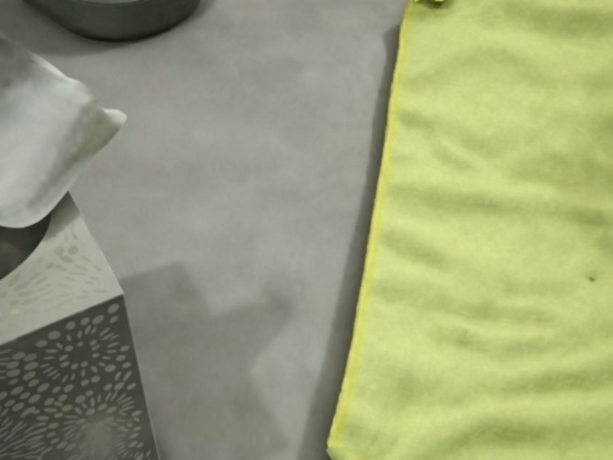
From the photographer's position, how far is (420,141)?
52.0 centimetres

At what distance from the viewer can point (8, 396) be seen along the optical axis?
29.9 cm

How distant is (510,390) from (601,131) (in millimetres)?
198

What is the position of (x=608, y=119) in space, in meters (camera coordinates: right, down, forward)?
(0.184, -0.067, 0.532)

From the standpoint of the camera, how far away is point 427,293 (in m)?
0.439

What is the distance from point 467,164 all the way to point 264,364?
171mm

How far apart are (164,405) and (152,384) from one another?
0.013m

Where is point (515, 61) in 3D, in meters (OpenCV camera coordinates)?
(0.135, -0.109, 0.565)

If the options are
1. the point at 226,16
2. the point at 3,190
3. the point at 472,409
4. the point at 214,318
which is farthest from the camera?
the point at 226,16

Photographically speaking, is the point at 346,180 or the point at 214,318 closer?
the point at 214,318

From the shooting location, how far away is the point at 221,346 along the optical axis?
43.4cm

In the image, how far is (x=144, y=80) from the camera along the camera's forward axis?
22.14 inches

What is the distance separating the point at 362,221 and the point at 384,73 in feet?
0.423

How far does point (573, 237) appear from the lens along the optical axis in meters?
0.469

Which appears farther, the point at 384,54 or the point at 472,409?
the point at 384,54

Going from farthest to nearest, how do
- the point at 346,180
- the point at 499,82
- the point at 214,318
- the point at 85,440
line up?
the point at 499,82 > the point at 346,180 > the point at 214,318 > the point at 85,440

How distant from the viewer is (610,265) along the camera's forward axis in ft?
1.509

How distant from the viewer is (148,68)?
0.570m

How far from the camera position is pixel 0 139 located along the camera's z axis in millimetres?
306

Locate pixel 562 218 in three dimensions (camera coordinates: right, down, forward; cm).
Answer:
(14.0, -0.6, 47.7)

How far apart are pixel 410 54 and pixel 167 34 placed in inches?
6.45

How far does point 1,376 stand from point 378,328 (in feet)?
0.624

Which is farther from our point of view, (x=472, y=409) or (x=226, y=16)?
(x=226, y=16)
